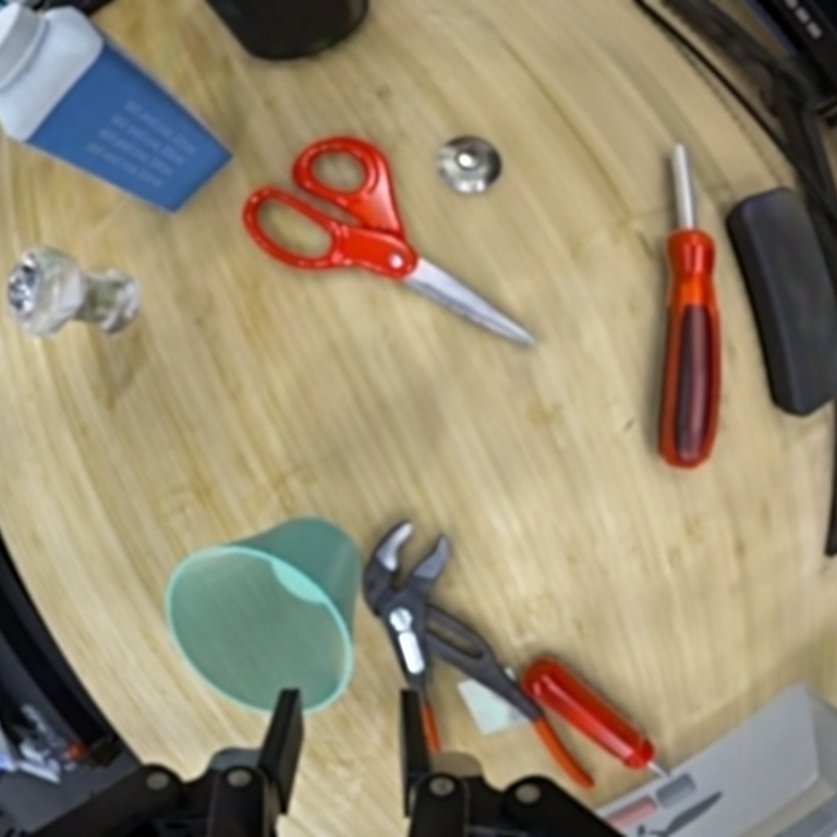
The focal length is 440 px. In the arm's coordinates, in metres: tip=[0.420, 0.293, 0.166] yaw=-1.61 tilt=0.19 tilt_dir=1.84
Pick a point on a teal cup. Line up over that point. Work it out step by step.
Teal cup: pixel (275, 582)
Going straight down, the gripper lands at: (396, 573)
Gap right in the image: about -0.066 m
Gap up in the image: about -0.010 m
Image right, in the arm's axes = (cos(yaw), sin(yaw)) = (cos(-1.61), sin(-1.61)) = (-0.039, -0.999)
Image up, in the arm's axes = (-sin(yaw), cos(yaw)) = (0.999, -0.039)
Move = gap right * image right + gap up * image up = -0.066 * (-0.039, -0.999) + (-0.010) * (0.999, -0.039) = (-0.007, 0.066) m
New position = tip + move = (0.420, 0.293) + (-0.007, 0.066) = (0.413, 0.359) m
Distance to move = sqrt((-0.007)^2 + 0.066^2) = 0.066 m
Lined up already (within 0.02 m)? 0.066 >= 0.02, so no
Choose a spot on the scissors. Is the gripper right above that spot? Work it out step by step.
Scissors: pixel (378, 211)
Going straight down, the gripper lands at: (396, 573)
Gap right in the image: about -0.009 m
Gap up in the image: about 0.182 m
Image right, in the arm's axes = (cos(yaw), sin(yaw)) = (cos(-1.61), sin(-1.61)) = (-0.039, -0.999)
Image up, in the arm's axes = (-sin(yaw), cos(yaw)) = (0.999, -0.039)
Move = gap right * image right + gap up * image up = -0.009 * (-0.039, -0.999) + 0.182 * (0.999, -0.039) = (0.182, 0.002) m
New position = tip + move = (0.420, 0.293) + (0.182, 0.002) = (0.602, 0.295) m
Distance to move = sqrt(0.182^2 + 0.002^2) = 0.182 m
Lined up (within 0.02 m)? 0.182 >= 0.02, so no
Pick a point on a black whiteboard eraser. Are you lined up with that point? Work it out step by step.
Black whiteboard eraser: pixel (783, 326)
Going straight down, the gripper lands at: (396, 573)
Gap right in the image: about 0.198 m
Gap up in the image: about 0.134 m
Image right, in the arm's axes = (cos(yaw), sin(yaw)) = (cos(-1.61), sin(-1.61)) = (-0.039, -0.999)
Image up, in the arm's axes = (-sin(yaw), cos(yaw)) = (0.999, -0.039)
Move = gap right * image right + gap up * image up = 0.198 * (-0.039, -0.999) + 0.134 * (0.999, -0.039) = (0.126, -0.203) m
New position = tip + move = (0.420, 0.293) + (0.126, -0.203) = (0.546, 0.090) m
Distance to move = sqrt(0.126^2 + (-0.203)^2) = 0.239 m
Lined up (within 0.02 m)? 0.239 >= 0.02, so no
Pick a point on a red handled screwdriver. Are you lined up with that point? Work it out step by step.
Red handled screwdriver: pixel (688, 346)
Going straight down, the gripper lands at: (396, 573)
Gap right in the image: about 0.133 m
Gap up in the image: about 0.119 m
Image right, in the arm's axes = (cos(yaw), sin(yaw)) = (cos(-1.61), sin(-1.61)) = (-0.039, -0.999)
Image up, in the arm's axes = (-sin(yaw), cos(yaw)) = (0.999, -0.039)
Move = gap right * image right + gap up * image up = 0.133 * (-0.039, -0.999) + 0.119 * (0.999, -0.039) = (0.114, -0.138) m
New position = tip + move = (0.420, 0.293) + (0.114, -0.138) = (0.534, 0.155) m
Distance to move = sqrt(0.114^2 + (-0.138)^2) = 0.179 m
Lined up (within 0.02 m)? 0.179 >= 0.02, so no
